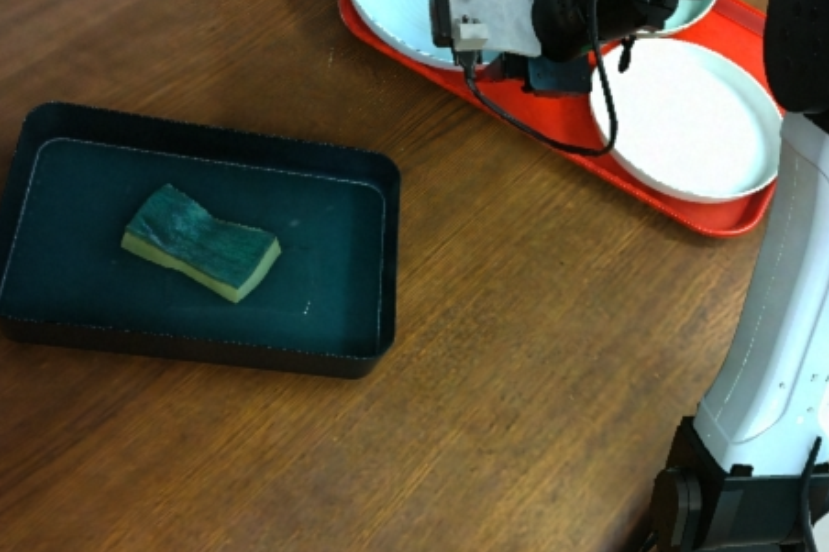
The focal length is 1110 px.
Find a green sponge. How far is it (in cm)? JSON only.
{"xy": [182, 224], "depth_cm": 77.6}
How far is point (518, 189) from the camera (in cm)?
91.1
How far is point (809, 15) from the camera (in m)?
0.49
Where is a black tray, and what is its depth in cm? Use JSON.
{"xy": [316, 327], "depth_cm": 77.9}
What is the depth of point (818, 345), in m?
0.56
